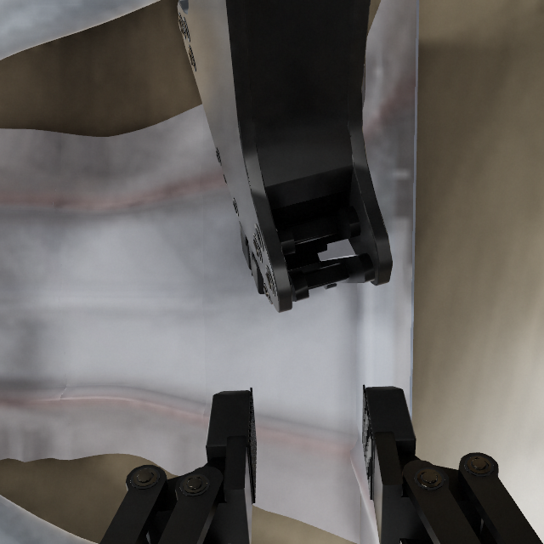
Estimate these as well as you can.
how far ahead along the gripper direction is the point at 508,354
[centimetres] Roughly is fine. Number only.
6
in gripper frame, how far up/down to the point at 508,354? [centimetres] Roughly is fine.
down by 3
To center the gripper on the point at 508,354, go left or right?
right
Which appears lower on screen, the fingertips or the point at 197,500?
the point at 197,500
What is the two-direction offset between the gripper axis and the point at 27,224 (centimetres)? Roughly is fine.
left by 9; up by 0
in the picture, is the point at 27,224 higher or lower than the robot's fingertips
higher
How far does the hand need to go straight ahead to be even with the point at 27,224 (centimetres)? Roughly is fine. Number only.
9
